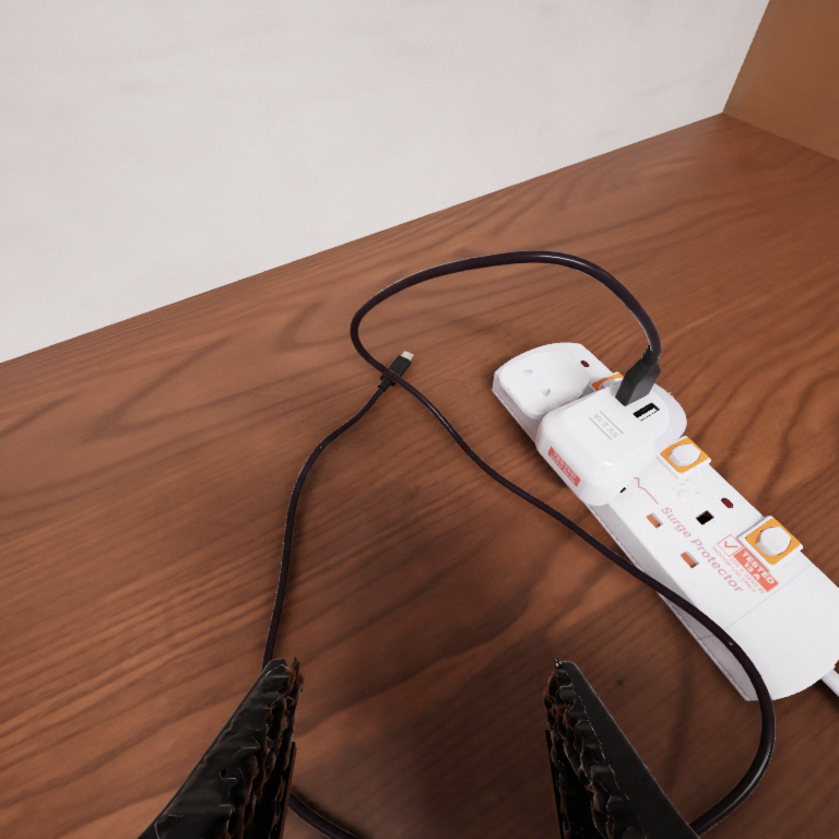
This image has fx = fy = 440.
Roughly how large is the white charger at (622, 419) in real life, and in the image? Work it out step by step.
Real span ≈ 6.9 cm
Edge pixels: (559, 475), (660, 387)
Span in pixels = √((660 − 559)² + (475 − 387)²) = 134 px
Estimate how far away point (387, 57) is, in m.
0.306
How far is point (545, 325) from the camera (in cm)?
32.9
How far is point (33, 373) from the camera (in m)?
0.329
